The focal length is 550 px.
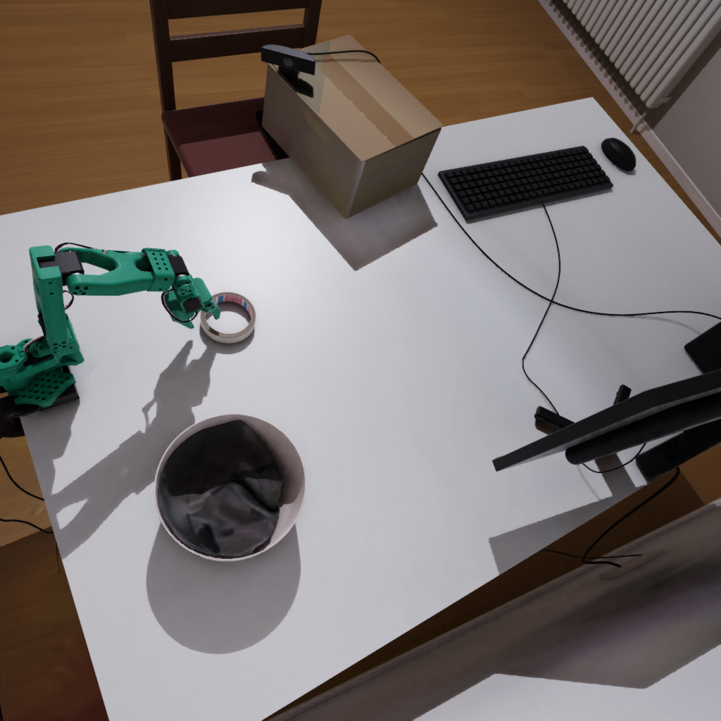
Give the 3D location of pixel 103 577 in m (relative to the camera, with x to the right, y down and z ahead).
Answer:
(-0.343, 0.290, 0.743)

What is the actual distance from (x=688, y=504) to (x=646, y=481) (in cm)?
103.4

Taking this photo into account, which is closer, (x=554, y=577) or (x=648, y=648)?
(x=648, y=648)

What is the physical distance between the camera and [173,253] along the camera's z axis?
2.505ft

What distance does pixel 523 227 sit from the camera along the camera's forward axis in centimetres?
122.0

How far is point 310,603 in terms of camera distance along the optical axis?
78.3cm

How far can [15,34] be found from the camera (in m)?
2.12

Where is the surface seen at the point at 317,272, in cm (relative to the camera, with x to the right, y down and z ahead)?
(-8.0, -16.5, 104.5)

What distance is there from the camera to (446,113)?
2.46m

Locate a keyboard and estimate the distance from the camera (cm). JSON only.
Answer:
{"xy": [543, 176], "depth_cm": 128.2}

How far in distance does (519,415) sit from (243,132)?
107.7 cm

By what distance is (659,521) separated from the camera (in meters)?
1.77

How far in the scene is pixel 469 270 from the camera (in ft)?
3.70

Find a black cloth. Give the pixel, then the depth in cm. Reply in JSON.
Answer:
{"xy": [230, 488], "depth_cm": 81.4}

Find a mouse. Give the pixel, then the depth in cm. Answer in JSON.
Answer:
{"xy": [619, 148], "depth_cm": 137.3}

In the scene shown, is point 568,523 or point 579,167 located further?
point 579,167

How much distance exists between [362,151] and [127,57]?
172.0 cm

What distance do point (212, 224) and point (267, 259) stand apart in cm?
12.4

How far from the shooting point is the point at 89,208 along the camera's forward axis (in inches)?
39.37

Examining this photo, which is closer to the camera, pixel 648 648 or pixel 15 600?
pixel 648 648
